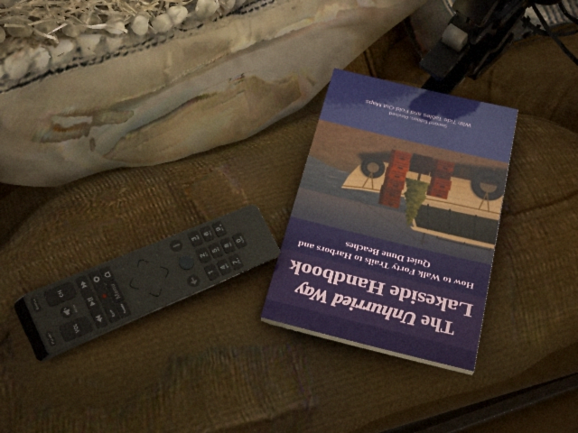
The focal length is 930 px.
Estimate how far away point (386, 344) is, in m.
0.651
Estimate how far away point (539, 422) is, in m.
1.128
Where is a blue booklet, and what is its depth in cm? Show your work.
Position in the image: (416, 224)
Opposite edges: (296, 197), (495, 242)
Span in pixels = √((495 - 296)² + (242 - 197)²) = 204 px
True span ≈ 15.2 cm
Depth = focal length · true span / span in pixels = 930 · 15.2 / 204 = 69.3 cm
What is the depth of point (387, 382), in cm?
67.7
